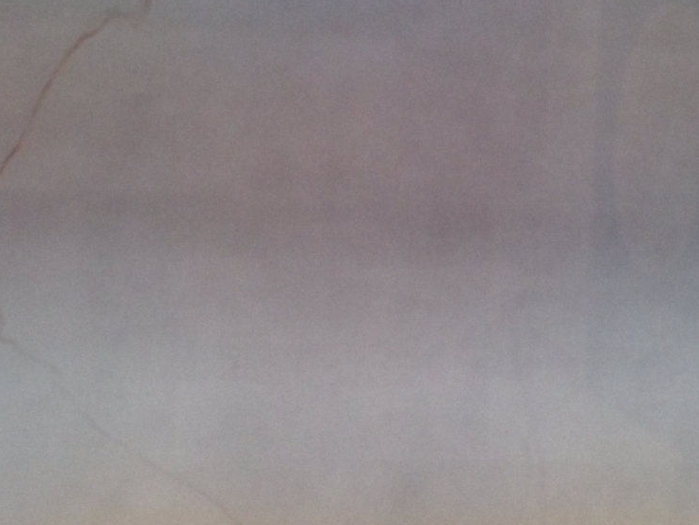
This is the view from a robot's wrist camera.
Operator: Determine whether the spot at (x=400, y=510) is positioned at a distance of less than 0.36 meters from the camera. True or false?
Robot: True.
Operator: Report the depth value at the spot at (x=137, y=364). (in m) Round it.
Robot: 0.26 meters.
Operator: Find the distance between the spot at (x=110, y=521) and the spot at (x=400, y=510). (in m) Round it.
Robot: 0.08 meters.
